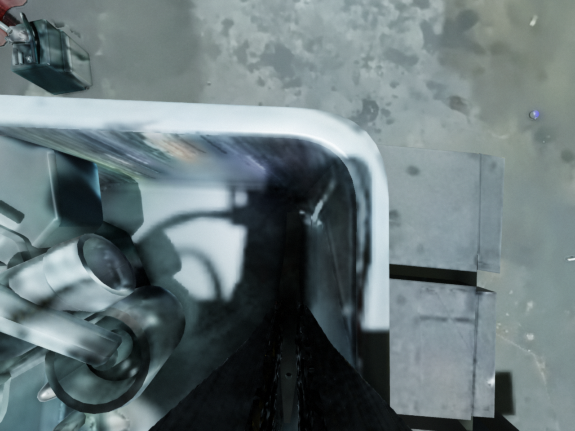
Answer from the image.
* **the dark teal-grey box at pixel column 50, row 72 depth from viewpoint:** 0.37 meters
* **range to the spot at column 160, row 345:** 0.08 meters
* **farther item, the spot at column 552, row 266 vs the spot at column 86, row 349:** the spot at column 552, row 266
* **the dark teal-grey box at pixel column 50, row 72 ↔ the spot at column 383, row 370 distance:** 0.70 meters
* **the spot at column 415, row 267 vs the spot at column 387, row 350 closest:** the spot at column 387, row 350
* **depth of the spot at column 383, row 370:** 0.06 meters
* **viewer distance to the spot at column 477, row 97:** 0.44 meters
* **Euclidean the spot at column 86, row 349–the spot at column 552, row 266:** 0.77 meters
